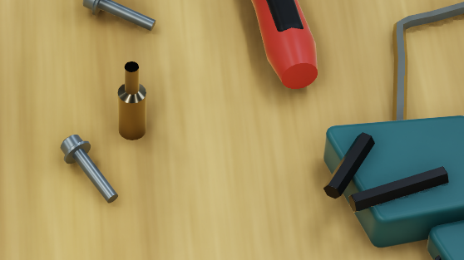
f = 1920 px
Input: How wide should I open the fingers to get around the small brown socket (cm)? A rough figure will do. Digits only.
Output: 1
